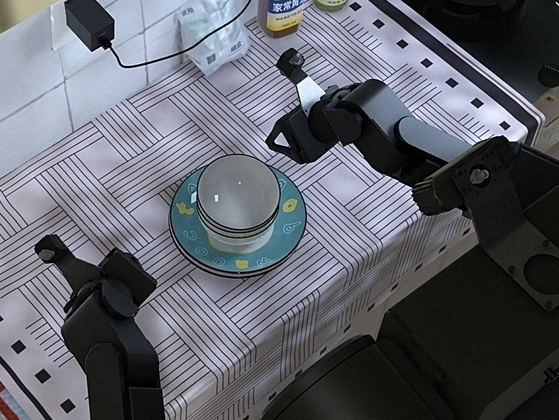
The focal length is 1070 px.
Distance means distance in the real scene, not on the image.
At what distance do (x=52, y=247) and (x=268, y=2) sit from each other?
65.9 cm

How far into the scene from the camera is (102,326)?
45.06 inches

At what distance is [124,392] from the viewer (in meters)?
1.11

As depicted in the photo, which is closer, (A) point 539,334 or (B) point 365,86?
(A) point 539,334

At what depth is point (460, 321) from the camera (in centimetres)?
88.9

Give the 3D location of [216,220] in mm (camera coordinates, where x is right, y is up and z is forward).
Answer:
(-88, -15, 1502)

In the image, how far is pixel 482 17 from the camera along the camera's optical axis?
191.3cm

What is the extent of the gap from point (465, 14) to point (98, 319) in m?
1.05

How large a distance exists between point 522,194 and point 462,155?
424mm

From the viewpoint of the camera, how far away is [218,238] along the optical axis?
149.2cm

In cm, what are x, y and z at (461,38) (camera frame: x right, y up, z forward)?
(31.8, 30.0, 188.6)

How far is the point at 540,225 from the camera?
0.95m

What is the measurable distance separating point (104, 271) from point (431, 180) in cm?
48.3

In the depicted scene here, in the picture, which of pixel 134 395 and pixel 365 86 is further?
pixel 365 86

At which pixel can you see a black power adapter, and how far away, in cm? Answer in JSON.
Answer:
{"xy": [95, 28], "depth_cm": 140.6}

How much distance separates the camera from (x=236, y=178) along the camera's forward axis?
1534mm

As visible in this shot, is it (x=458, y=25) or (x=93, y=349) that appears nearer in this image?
(x=93, y=349)

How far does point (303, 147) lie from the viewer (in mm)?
1370

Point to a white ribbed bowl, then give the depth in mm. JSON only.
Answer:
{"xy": [245, 205], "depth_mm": 1528}
